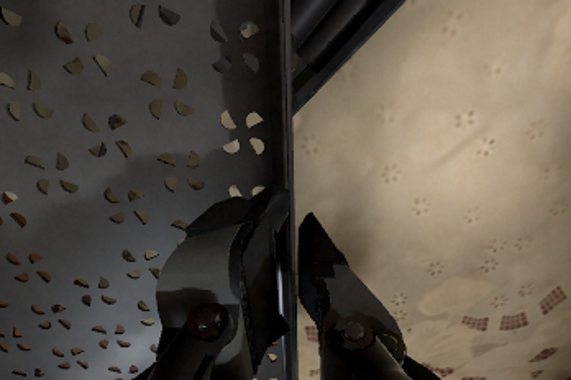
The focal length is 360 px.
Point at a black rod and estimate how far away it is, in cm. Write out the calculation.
Location: (347, 13)
Endpoints: (324, 15), (350, 38)
Span in pixels = sqrt((350 - 324)**2 + (38 - 15)**2) = 35 px
True span ~ 1.4 cm
Distance = focal length * true span / span in pixels = 360 * 1.4 / 35 = 14.4 cm
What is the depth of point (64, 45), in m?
0.105
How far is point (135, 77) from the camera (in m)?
0.110
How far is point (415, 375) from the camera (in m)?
0.088
